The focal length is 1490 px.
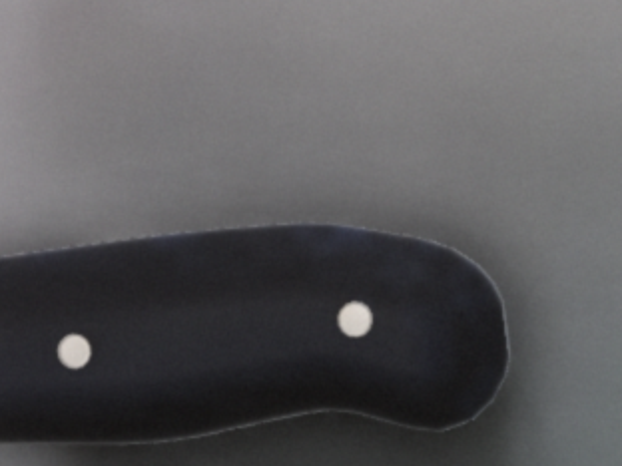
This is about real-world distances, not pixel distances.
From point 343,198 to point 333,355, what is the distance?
3.3cm

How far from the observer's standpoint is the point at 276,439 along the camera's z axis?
23.2 centimetres

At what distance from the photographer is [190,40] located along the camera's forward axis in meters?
0.236

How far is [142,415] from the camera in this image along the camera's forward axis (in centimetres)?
21.4

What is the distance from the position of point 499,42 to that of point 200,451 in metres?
0.079

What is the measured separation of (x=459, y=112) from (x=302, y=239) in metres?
0.036

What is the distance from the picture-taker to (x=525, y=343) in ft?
0.743

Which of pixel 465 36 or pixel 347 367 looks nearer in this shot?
pixel 347 367

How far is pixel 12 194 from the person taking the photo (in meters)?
0.240

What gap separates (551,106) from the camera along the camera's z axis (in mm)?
227

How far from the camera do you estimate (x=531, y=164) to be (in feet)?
0.745

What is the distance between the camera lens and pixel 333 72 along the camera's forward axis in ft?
0.763

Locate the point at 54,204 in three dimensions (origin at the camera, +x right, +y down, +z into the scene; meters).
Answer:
(-0.040, -0.004, 0.239)

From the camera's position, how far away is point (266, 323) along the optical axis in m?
0.209

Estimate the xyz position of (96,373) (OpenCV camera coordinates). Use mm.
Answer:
(-30, 20, 214)

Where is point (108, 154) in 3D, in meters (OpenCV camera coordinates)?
(-0.032, -0.012, 0.238)

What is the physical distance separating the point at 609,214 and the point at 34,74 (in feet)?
0.304

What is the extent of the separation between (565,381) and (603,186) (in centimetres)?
3.0

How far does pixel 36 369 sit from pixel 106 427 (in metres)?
0.013
